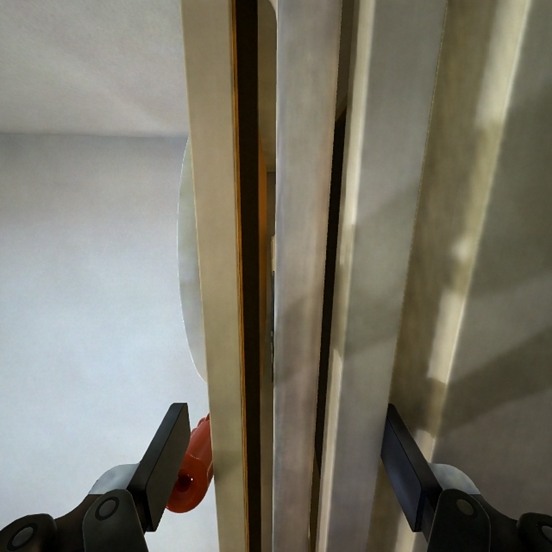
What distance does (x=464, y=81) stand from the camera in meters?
0.083

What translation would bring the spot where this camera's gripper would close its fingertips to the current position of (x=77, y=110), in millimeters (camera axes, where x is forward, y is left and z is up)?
(431, 445, 430)

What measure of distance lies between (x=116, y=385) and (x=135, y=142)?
886mm

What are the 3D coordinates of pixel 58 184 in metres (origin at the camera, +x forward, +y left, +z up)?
(0.798, 0.687, 0.290)

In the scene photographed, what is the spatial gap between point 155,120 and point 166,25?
0.372 meters

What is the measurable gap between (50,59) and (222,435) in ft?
1.802

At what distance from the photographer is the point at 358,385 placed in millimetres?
99

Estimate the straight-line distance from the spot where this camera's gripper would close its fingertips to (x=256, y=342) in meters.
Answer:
0.031

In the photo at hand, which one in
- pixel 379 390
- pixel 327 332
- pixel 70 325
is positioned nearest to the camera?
pixel 379 390

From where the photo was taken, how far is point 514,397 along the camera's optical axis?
0.333 ft

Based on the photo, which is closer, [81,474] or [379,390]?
[379,390]

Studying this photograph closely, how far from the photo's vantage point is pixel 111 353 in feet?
3.120

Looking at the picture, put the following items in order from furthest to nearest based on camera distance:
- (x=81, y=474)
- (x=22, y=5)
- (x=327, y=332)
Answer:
(x=81, y=474) → (x=22, y=5) → (x=327, y=332)

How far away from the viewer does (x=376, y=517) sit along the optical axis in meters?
0.134

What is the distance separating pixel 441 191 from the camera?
92mm

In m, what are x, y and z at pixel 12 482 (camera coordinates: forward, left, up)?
(1.113, 1.160, -0.909)

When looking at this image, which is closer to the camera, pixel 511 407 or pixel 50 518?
pixel 50 518

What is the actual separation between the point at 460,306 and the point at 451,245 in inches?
0.89

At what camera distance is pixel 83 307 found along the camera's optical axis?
0.904m

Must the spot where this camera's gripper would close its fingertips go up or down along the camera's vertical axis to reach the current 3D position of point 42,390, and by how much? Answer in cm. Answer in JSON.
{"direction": "down", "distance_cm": 38.5}

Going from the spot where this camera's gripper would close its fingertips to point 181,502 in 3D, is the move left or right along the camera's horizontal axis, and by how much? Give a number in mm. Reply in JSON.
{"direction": "left", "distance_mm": 55}

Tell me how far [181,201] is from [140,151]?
797 millimetres

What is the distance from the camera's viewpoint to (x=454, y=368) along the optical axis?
0.321 feet

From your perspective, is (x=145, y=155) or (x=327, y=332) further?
(x=145, y=155)

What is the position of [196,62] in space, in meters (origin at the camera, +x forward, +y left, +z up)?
(0.096, 0.030, 0.081)

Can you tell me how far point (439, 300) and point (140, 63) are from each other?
49.8 cm

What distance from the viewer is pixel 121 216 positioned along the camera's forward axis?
824 millimetres
